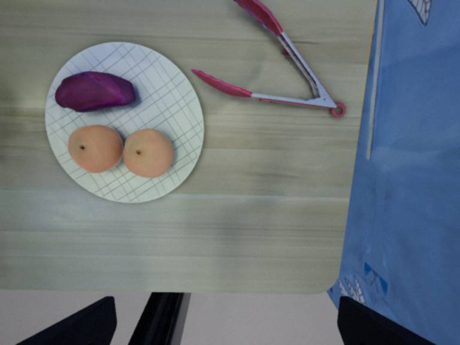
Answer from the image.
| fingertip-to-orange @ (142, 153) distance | 27 cm. |
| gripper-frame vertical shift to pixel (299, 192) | 4 cm down. |
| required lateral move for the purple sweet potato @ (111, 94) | Left. |
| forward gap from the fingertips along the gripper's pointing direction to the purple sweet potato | 25 cm. |
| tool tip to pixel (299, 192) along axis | 30 cm. |
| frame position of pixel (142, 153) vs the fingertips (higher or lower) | Higher. |
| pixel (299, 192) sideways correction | 12 cm to the right. |
